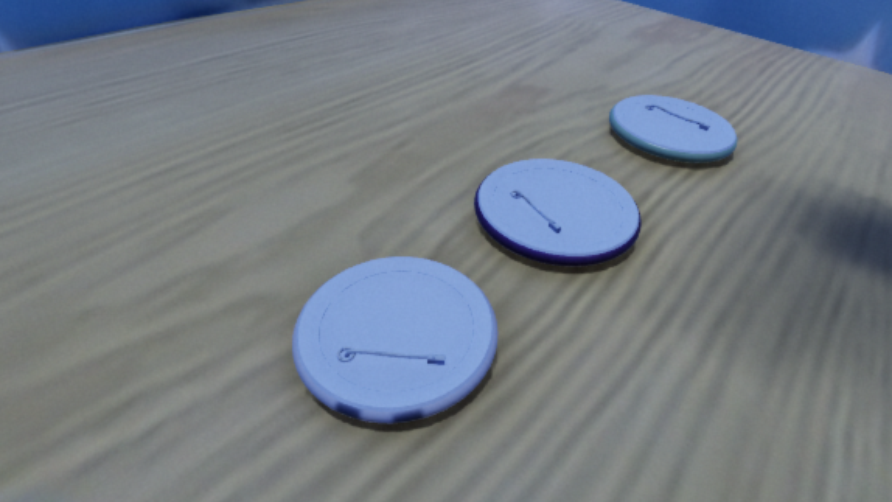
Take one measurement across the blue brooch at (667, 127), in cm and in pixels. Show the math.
Actual size ≈ 4.8 cm
Opposite edges: (610, 111), (736, 147)
Size in pixels = √((736 - 610)² + (147 - 111)²) = 131 px
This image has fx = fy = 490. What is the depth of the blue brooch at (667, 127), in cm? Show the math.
Depth = focal length · actual size / size in pixels = 490 · 4.8 / 131 = 18.0 cm
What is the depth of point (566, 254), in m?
0.129
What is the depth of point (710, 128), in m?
0.194
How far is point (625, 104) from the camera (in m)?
0.201
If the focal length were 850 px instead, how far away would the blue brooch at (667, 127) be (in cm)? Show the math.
Depth = focal length · actual size / size in pixels = 850 · 4.8 / 131 = 31.1 cm
